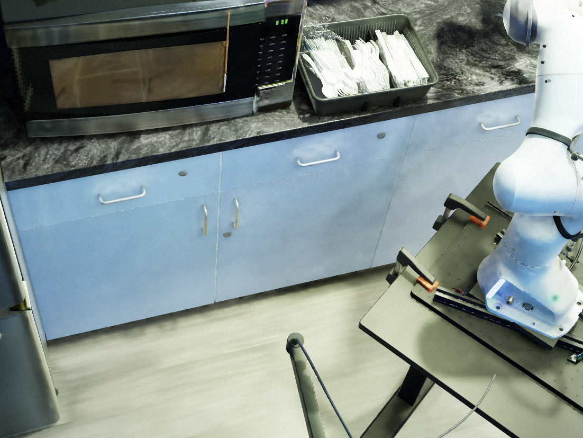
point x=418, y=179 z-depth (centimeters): 249
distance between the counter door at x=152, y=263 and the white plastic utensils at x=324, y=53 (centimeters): 71
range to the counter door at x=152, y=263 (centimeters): 242
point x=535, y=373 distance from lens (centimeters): 187
